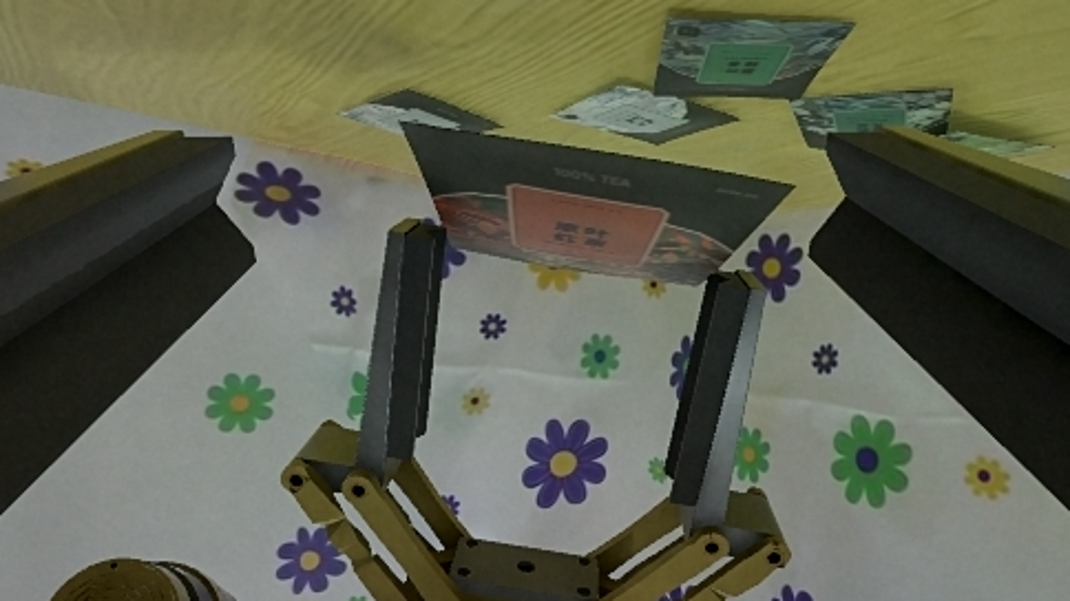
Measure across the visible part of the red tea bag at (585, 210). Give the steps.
Physical size: about 7.9 cm
Edge pixels: (426, 186), (749, 235)
Size in pixels = sqrt((749 - 426)^2 + (235 - 186)^2) = 327 px
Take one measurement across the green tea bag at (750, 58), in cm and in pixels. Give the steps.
Physical size: about 7.8 cm
Edge pixels: (658, 57), (826, 60)
Size in pixels = sqrt((826 - 658)^2 + (60 - 57)^2) = 168 px
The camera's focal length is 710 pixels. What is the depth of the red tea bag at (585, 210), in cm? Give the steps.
Depth = focal length * physical size / size in pixels = 710 * 7.9 / 327 = 17.2 cm
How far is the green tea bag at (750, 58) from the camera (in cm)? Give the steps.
Depth = focal length * physical size / size in pixels = 710 * 7.8 / 168 = 33.0 cm
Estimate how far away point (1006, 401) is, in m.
0.07
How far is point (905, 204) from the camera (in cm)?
8.8
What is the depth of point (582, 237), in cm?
18.5
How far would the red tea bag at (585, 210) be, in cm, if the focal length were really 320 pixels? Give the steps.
Depth = focal length * physical size / size in pixels = 320 * 7.9 / 327 = 7.7 cm
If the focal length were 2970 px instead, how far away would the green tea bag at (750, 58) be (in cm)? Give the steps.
Depth = focal length * physical size / size in pixels = 2970 * 7.8 / 168 = 137.9 cm
